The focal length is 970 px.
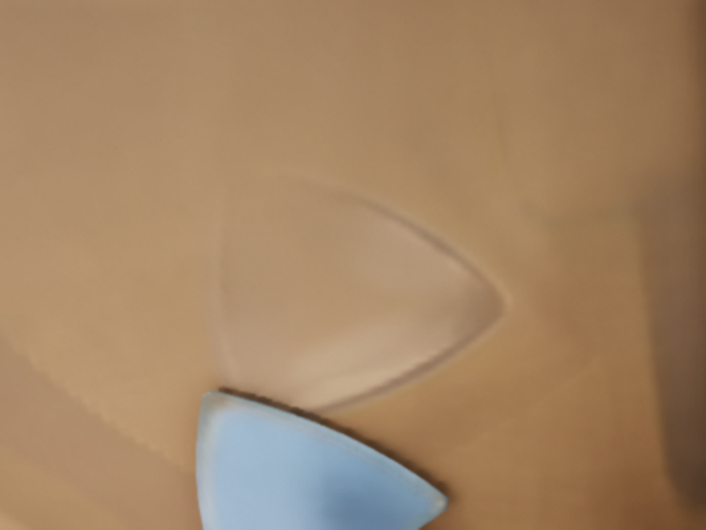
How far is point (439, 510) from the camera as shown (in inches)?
5.72

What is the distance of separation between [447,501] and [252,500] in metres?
0.029

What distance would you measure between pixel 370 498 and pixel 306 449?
0.042 feet

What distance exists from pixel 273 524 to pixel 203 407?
0.022 m

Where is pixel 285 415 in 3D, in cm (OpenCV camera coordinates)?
(-1.0, 2.1, 13.8)

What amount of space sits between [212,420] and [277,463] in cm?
1.2

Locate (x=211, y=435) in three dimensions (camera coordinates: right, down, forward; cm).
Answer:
(-2.0, 2.4, 13.8)

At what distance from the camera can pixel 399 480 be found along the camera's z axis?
142 millimetres

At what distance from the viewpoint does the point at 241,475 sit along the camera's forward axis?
14.1 cm

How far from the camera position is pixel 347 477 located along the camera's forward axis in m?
0.142

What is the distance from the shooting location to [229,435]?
13.8 centimetres

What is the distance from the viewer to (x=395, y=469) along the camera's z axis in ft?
0.466

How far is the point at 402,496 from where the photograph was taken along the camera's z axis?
0.471ft

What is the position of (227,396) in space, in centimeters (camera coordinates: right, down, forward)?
(-1.8, 1.9, 13.6)

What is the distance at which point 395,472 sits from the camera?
0.466ft

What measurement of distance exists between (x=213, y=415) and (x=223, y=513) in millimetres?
17

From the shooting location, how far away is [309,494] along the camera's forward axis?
143mm
